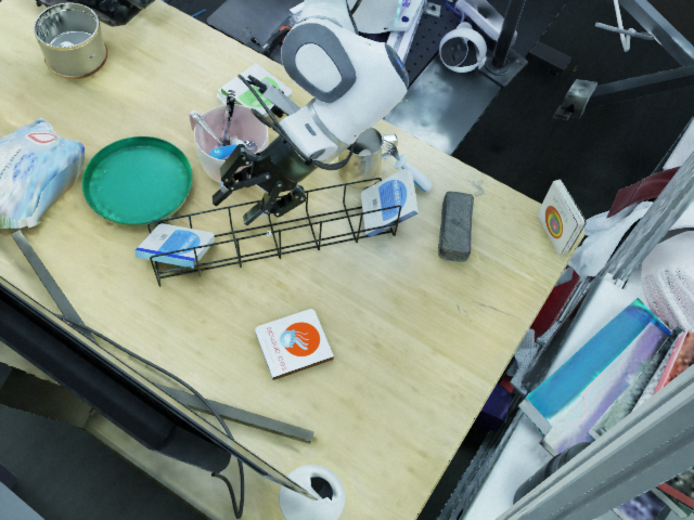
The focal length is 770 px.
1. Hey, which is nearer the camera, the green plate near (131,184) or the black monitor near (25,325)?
the black monitor
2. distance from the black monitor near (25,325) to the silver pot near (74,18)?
0.89 metres
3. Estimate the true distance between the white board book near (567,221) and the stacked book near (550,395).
0.29 metres
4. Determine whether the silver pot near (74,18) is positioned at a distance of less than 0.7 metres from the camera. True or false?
false
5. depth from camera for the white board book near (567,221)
1.28 metres
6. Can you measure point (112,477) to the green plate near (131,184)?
0.83 metres
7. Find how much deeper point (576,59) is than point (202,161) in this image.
1.31 metres
